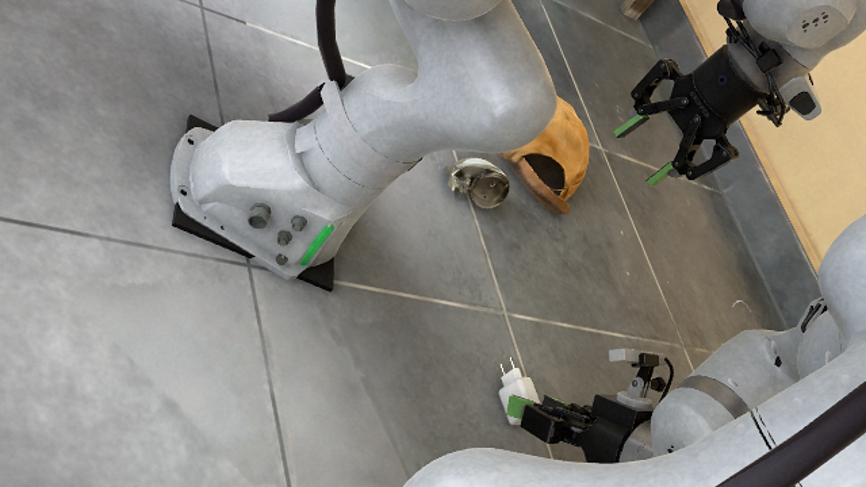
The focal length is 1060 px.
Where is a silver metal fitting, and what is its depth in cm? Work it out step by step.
Pixel: (487, 187)
Endpoints: (448, 163), (505, 196)
Size in the image = √((505 − 448)² + (196 − 163)²) = 66 px
Physical size ≈ 10.0 cm
Distance = focal length × physical size ÷ size in the image = 1060 × 10.0 ÷ 66 = 160.6 cm
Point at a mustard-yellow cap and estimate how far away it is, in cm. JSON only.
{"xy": [555, 140], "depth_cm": 163.5}
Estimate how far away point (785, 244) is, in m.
1.992
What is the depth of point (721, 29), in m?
2.209
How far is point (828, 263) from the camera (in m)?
0.678
